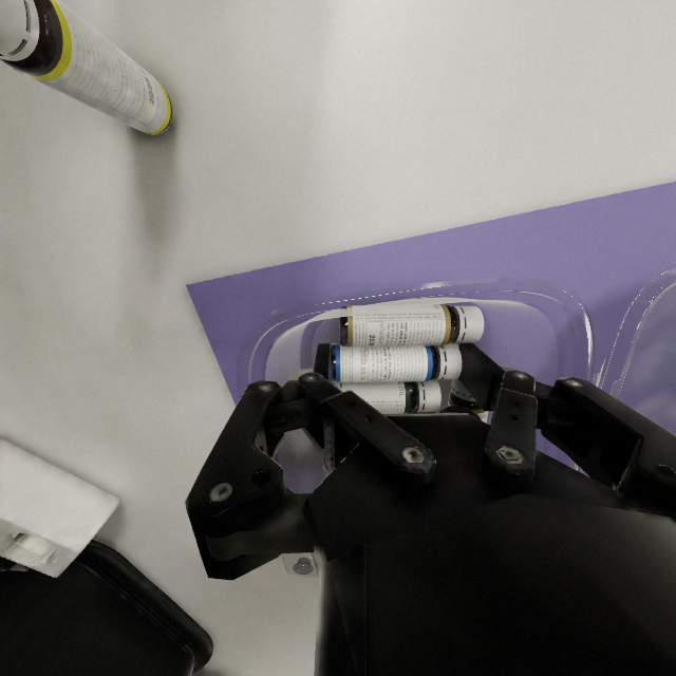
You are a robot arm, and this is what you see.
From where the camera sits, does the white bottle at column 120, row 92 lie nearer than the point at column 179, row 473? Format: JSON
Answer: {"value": true}
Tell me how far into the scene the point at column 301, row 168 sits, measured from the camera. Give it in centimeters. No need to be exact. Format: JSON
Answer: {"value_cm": 14}
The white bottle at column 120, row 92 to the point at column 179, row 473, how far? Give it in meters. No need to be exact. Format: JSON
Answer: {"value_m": 0.24}
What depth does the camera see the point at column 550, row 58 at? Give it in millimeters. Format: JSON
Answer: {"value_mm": 127}
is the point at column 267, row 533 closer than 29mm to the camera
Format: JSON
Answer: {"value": false}
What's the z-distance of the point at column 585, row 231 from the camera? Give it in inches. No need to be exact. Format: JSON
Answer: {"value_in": 6}
